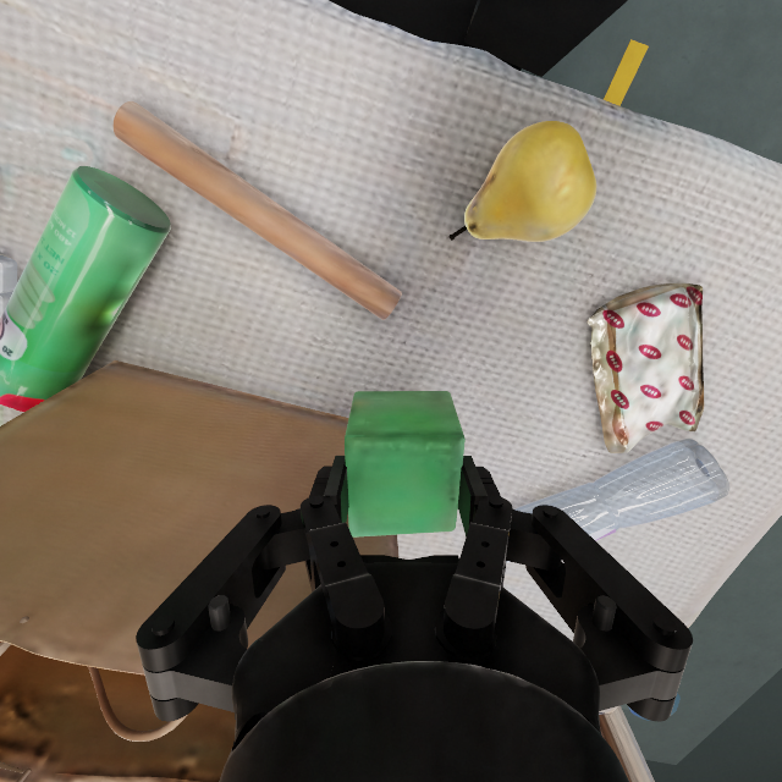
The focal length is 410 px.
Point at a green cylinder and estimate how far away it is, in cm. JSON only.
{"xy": [45, 323], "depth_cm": 31.5}
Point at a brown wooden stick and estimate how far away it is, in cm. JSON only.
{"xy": [341, 271], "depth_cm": 33.5}
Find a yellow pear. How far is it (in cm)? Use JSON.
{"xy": [541, 154], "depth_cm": 26.5}
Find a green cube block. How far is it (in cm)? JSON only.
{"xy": [383, 451], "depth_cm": 17.6}
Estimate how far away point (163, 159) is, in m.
0.303
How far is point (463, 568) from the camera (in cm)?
11.2
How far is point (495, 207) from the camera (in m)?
0.297
